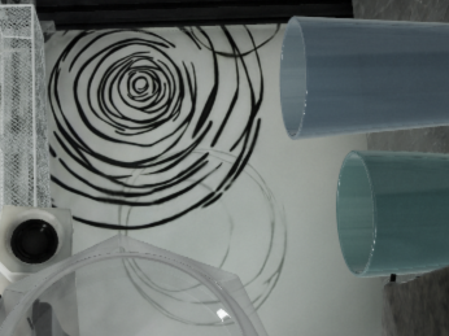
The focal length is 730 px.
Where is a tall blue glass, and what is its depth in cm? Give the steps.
Pixel: (374, 86)
Opposite edges: (399, 20), (399, 129)
Apparent span = 129 - 20 = 109 px
Actual span: about 7.2 cm
Depth = focal length * actual span / apparent span = 730 * 7.2 / 109 = 48.2 cm
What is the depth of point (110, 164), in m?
0.85
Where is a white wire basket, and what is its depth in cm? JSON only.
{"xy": [40, 59], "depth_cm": 80.5}
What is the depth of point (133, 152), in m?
0.85
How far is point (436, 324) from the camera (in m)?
0.09
